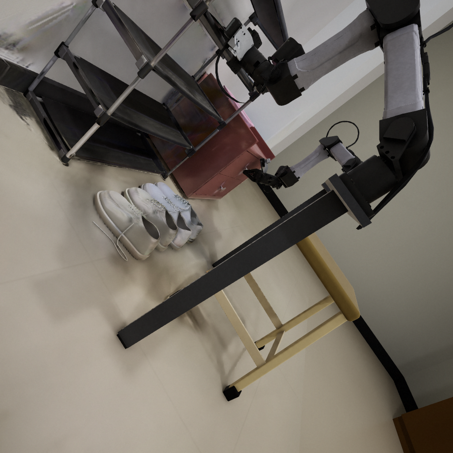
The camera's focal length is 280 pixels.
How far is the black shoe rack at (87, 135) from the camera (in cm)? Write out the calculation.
Actual size ≈ 56.4 cm
Opposite edges: (58, 152), (211, 16)
Size in the image = √((211 − 58)² + (152 − 16)²) = 205 px
Distance from the camera = focal length × actual size ÷ size in the image = 280 × 56.4 ÷ 205 = 77.0 cm
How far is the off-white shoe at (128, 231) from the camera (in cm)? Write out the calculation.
Actual size ≈ 23.1 cm
Opposite edges: (94, 197), (150, 253)
Size in the image = √((150 − 94)² + (253 − 197)²) = 79 px
Distance from the camera = focal length × actual size ÷ size in the image = 280 × 23.1 ÷ 79 = 81.9 cm
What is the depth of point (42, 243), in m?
0.618
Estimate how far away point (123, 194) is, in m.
0.985
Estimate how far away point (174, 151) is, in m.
1.386
